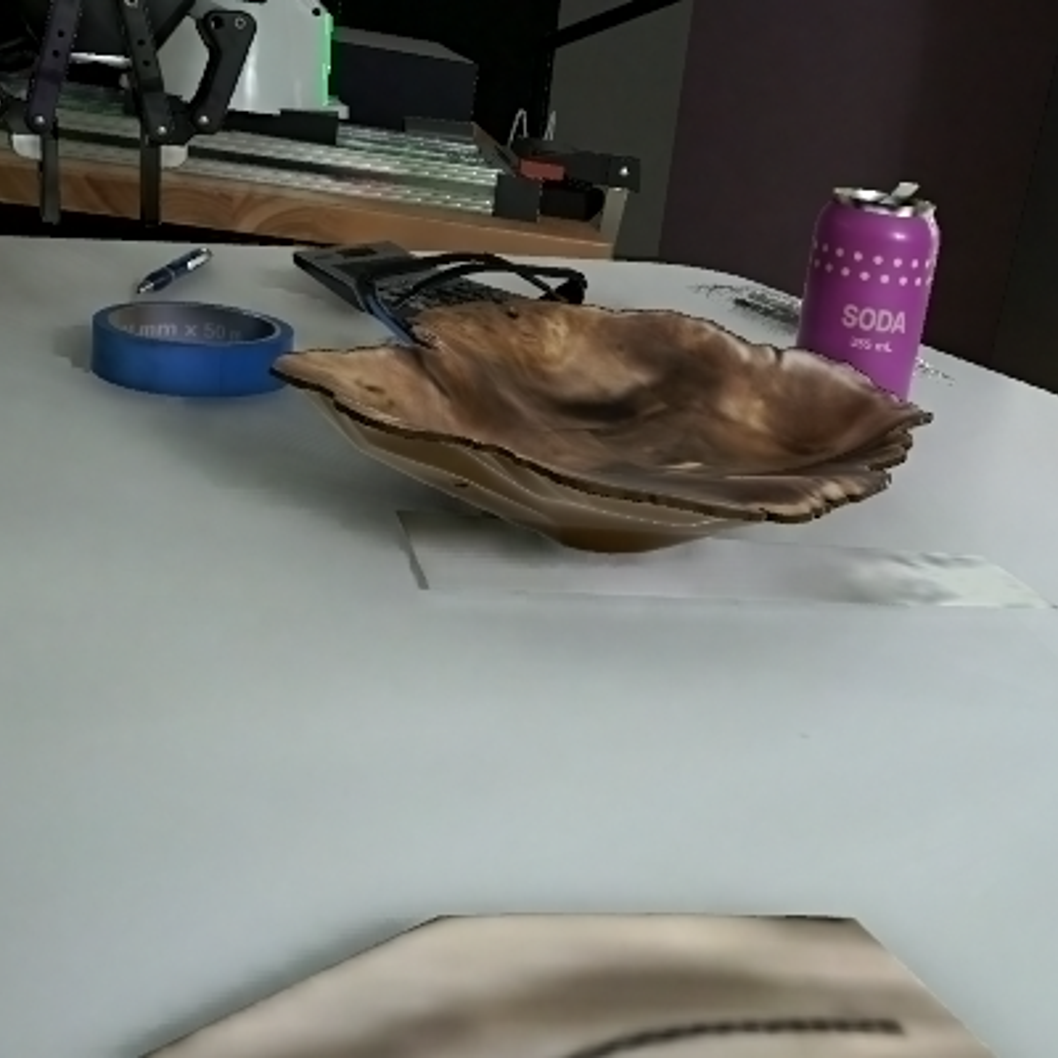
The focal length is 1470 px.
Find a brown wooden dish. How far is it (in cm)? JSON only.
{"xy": [649, 424], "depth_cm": 68.6}
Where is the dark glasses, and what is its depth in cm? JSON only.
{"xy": [572, 286], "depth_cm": 83.0}
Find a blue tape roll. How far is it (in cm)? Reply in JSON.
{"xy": [218, 350], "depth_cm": 67.5}
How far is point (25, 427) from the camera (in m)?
0.608
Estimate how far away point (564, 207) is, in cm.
133.5
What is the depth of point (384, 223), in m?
1.182
